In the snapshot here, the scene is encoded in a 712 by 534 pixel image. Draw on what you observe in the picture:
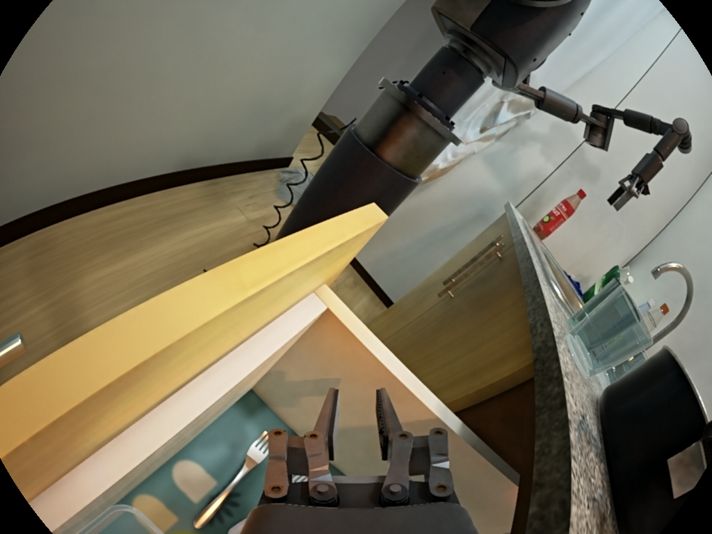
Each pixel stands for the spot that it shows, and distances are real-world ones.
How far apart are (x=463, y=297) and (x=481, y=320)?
0.560 ft

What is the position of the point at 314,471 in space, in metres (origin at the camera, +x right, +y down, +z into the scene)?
(-0.018, 0.089, 0.098)

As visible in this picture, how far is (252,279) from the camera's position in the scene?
11.2 centimetres

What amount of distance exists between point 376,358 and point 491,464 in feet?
0.579

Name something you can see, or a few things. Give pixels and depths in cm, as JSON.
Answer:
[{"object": "silver metal fork", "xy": [252, 459], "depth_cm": 29.3}, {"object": "red drink bottle", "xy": [553, 221], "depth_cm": 74.9}, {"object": "metallic tap", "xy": [655, 272], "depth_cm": 38.2}, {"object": "steel sink", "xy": [561, 277], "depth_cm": 69.2}]

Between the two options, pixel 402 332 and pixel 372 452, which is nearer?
pixel 372 452

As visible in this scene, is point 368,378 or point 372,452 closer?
point 368,378

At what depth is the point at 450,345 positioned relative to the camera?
41.3 centimetres

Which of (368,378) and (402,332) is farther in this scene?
(402,332)

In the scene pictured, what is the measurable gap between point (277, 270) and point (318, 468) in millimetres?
93

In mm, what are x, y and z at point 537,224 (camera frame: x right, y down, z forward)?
(615, -145, 797)

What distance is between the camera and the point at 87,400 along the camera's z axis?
4.7cm

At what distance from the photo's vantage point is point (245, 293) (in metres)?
0.106

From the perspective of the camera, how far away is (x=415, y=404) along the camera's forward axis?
0.740 ft

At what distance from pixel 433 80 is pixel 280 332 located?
43.6cm

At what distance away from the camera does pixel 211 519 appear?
20.7cm

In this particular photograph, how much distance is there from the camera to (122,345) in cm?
6.3

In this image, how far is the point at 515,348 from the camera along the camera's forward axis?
26.3 centimetres
